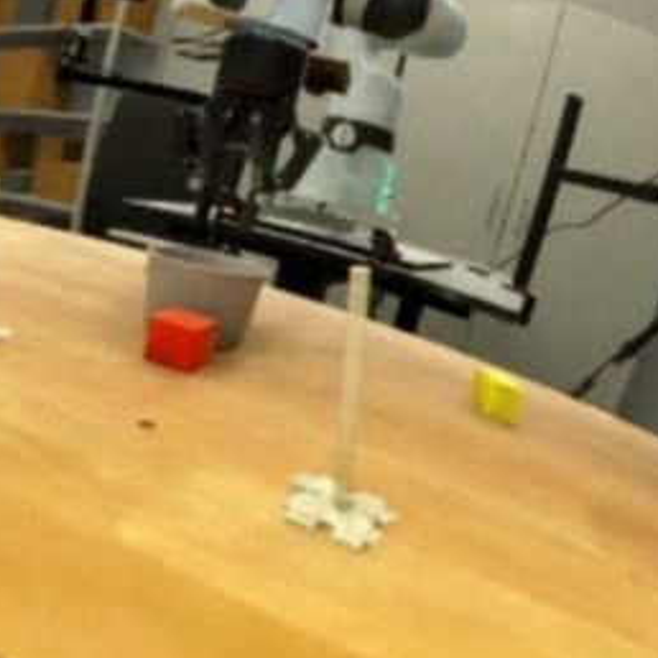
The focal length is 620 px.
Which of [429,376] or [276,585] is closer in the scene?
[276,585]

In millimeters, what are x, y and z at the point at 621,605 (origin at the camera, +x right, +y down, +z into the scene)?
(135, 115, 238)

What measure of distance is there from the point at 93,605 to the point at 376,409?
0.264 meters

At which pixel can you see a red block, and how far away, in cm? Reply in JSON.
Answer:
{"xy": [169, 350], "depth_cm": 36.1}

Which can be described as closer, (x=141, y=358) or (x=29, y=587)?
(x=29, y=587)

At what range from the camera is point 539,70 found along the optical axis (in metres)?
2.003

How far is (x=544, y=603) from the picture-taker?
22.4 cm

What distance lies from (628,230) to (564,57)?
2.089 feet

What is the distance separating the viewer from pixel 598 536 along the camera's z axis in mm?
305

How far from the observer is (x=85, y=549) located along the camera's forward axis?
17.7 centimetres

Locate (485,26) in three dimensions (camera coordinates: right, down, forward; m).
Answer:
(0.566, -1.105, 2.036)

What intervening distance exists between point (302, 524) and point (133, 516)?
6.5 centimetres

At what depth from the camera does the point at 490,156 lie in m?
2.098

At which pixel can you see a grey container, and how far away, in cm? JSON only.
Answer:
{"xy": [225, 302], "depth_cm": 40.3}

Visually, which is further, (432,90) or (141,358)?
(432,90)

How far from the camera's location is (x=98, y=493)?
0.212 m

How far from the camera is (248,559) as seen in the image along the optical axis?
199 mm

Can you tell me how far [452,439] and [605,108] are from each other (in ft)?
6.539

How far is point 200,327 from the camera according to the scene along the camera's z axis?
0.361m
